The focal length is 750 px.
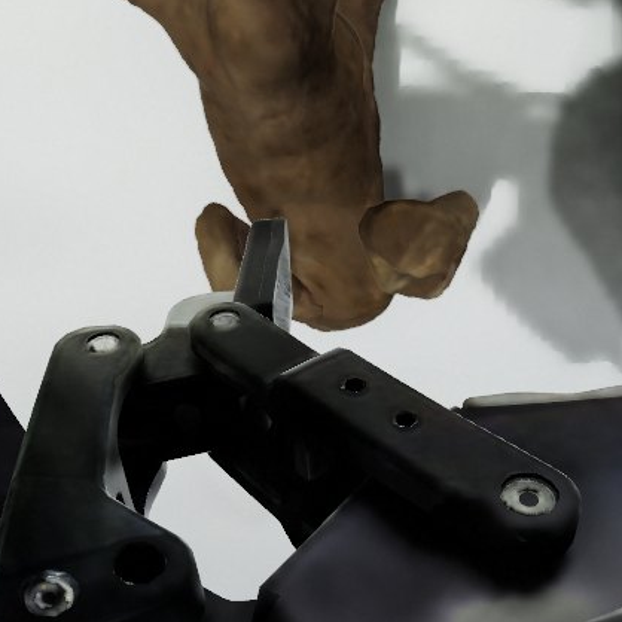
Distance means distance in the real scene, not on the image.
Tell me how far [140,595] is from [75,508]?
1.6 cm

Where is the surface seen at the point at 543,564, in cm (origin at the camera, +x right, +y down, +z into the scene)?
(2.4, 2.7, 7.3)

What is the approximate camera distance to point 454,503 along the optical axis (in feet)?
0.25

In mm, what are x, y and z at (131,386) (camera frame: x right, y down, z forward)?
(-27, 11, 110)

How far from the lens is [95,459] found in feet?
0.29

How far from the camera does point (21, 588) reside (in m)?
0.07

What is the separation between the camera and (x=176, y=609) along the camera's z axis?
0.07 metres

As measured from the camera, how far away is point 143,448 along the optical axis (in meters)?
0.12

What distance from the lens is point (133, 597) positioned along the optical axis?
2.79 inches

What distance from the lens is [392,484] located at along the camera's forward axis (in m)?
0.08

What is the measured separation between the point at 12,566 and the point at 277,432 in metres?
0.04

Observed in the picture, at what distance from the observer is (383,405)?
9.0cm
